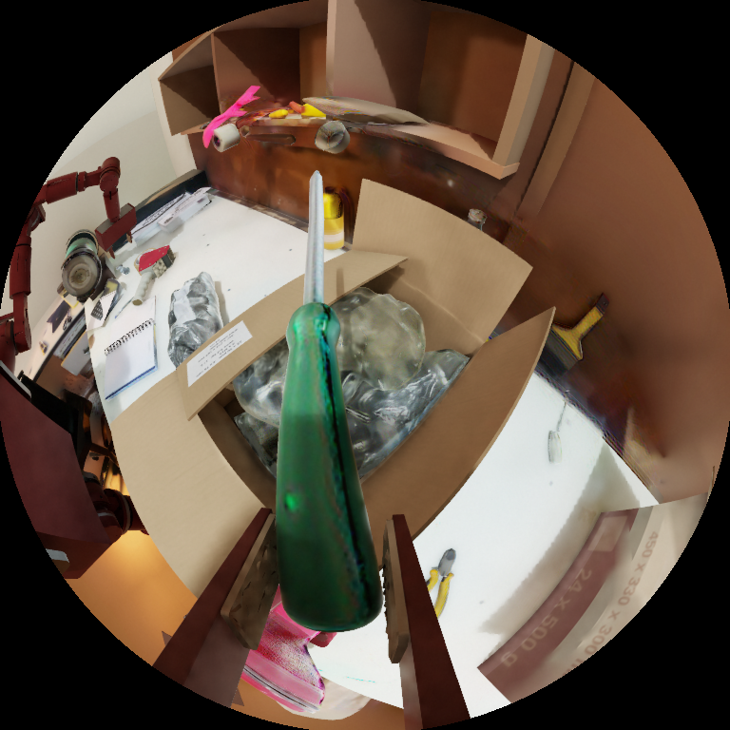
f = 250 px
What's the distance from my viewpoint to the open spiral notebook at 121,358? In millimetres, please.
Somewhere near 450 millimeters.
What's the distance from my viewpoint to the round grey-faced cylinder at 95,272? In millimetres, please.
Somewhere near 481 millimeters.
What's the distance from my viewpoint to the paint brush at 566,352? In millimetres, please.
Somewhere near 429 millimeters.
What's the distance from my viewpoint to the green screwdriver at 308,483? In millimetres, please.
Somewhere near 59 millimeters.
What's the distance from my viewpoint to the surface at 425,322? In millimetres, please.
Somewhere near 411 millimeters.
What's the distance from my viewpoint to the surface at 307,418? In millimetres, please.
Somewhere near 68 millimeters.
I want the one farther from the camera, the surface at 199,368 or the surface at 456,501.
My answer is the surface at 456,501.
